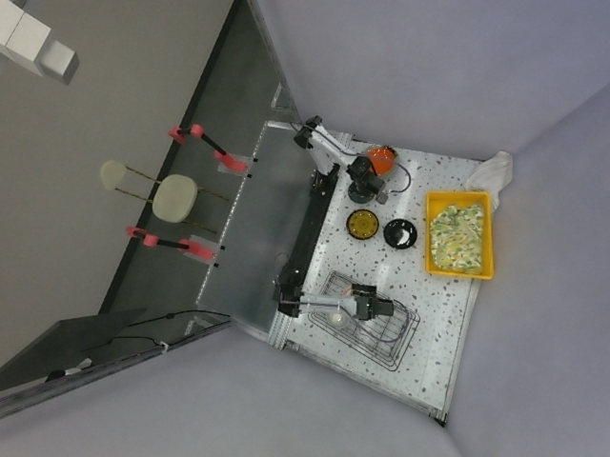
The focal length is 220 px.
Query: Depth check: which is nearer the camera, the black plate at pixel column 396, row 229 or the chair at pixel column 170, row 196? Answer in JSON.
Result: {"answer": "black plate"}
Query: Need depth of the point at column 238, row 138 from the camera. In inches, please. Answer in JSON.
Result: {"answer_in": 94.0}
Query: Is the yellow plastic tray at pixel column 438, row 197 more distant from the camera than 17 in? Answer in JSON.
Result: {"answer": true}
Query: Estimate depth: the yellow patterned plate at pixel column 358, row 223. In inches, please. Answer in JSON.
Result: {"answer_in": 43.2}
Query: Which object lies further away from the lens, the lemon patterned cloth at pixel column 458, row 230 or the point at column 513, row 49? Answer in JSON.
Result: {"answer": "lemon patterned cloth at pixel column 458, row 230"}
